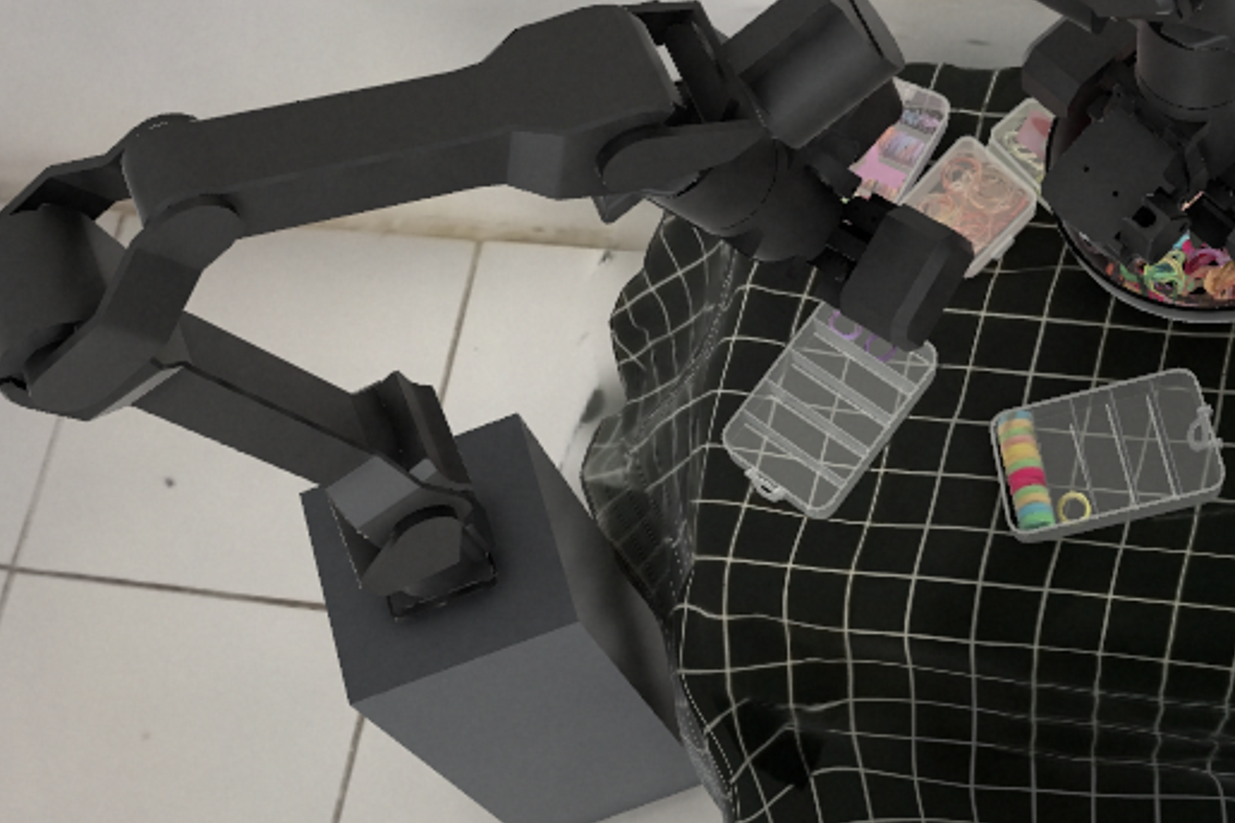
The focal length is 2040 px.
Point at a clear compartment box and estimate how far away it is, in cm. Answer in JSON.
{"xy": [1080, 436], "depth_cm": 114.8}
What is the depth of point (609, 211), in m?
0.928
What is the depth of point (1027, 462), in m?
1.128
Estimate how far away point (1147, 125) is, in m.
0.973
